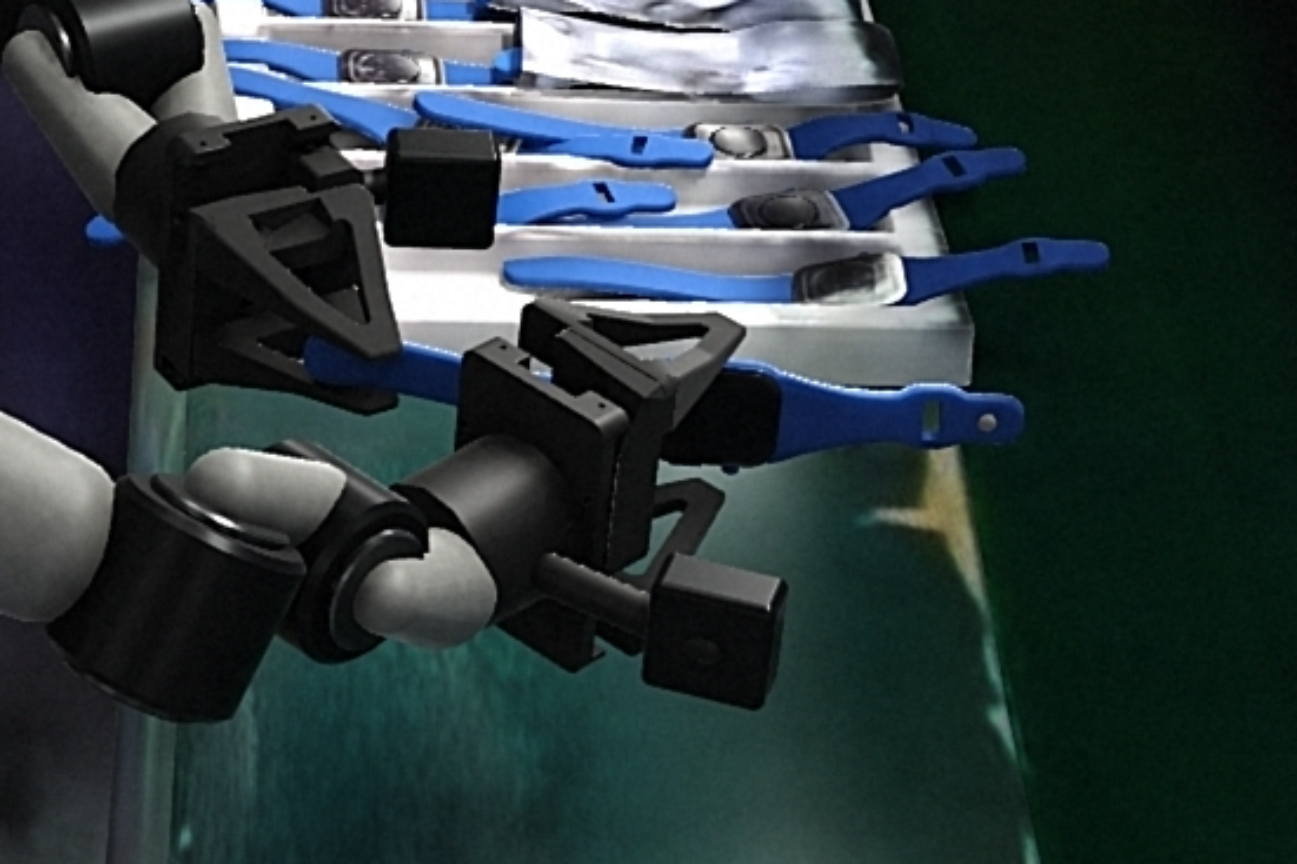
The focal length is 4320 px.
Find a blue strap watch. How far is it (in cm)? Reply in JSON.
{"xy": [813, 281], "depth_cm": 180.5}
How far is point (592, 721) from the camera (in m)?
1.584
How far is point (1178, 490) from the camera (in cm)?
175.2
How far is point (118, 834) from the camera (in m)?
1.506
